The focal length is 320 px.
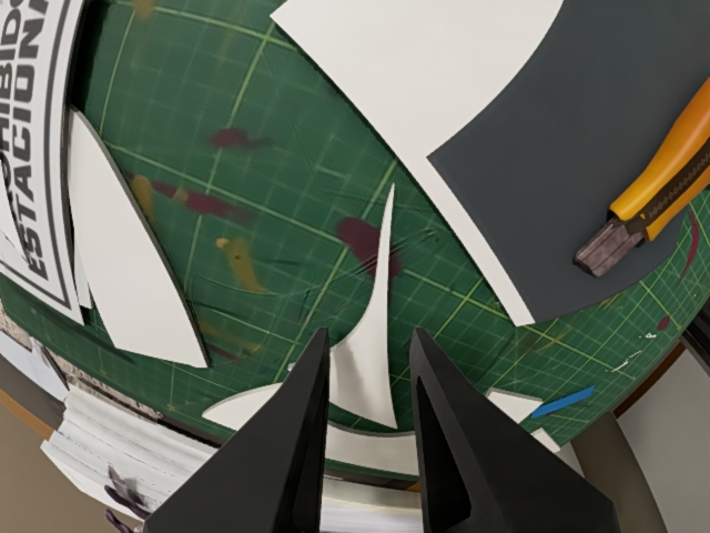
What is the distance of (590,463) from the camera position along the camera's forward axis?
104.8 centimetres

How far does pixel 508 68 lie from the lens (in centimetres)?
7.1

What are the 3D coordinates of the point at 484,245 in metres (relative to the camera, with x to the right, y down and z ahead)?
(0.043, -0.007, 0.100)

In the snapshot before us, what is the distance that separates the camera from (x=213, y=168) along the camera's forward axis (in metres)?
0.09

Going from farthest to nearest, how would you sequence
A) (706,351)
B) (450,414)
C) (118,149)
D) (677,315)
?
(706,351)
(677,315)
(118,149)
(450,414)

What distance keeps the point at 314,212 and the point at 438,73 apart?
56 mm

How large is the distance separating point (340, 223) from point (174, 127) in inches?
2.48

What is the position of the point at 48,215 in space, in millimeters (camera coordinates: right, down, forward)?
(-130, -21, 89)

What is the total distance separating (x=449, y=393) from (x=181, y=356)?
0.12m

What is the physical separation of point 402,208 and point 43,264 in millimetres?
169

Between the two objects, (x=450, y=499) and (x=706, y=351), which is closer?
(x=450, y=499)

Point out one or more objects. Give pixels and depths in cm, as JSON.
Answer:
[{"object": "white pointed scrap", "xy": [367, 374], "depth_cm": 13.0}, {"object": "white curved offcut", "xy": [143, 278], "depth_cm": 10.7}, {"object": "dark purple glasses", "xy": [119, 496], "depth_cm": 11.7}, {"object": "white notepad", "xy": [176, 473], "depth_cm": 16.0}, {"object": "yellow utility knife", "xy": [663, 192], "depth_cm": 7.4}]

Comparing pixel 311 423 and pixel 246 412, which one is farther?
pixel 246 412

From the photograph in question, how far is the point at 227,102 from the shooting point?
80 millimetres

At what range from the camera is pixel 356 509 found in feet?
0.67

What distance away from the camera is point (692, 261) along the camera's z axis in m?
0.11

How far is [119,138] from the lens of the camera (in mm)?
83

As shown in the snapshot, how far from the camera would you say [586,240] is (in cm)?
9.8
